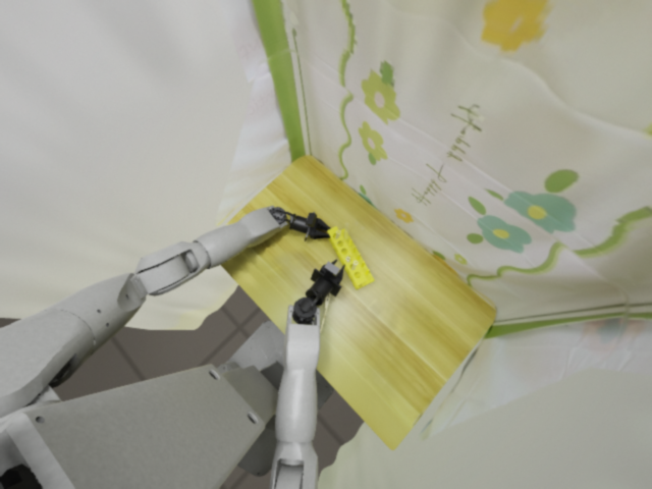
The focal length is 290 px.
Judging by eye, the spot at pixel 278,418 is 28.3in from the camera.
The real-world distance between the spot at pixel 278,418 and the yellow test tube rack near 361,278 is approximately 19.1in.
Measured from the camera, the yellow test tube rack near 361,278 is 39.5in away.
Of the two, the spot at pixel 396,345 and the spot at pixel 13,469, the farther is the spot at pixel 396,345.
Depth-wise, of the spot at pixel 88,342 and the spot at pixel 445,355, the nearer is the spot at pixel 88,342.
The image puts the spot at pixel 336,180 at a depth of 47.8in.
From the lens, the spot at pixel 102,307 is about 21.7in away.
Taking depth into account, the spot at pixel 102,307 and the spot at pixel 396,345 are 33.6in apart.
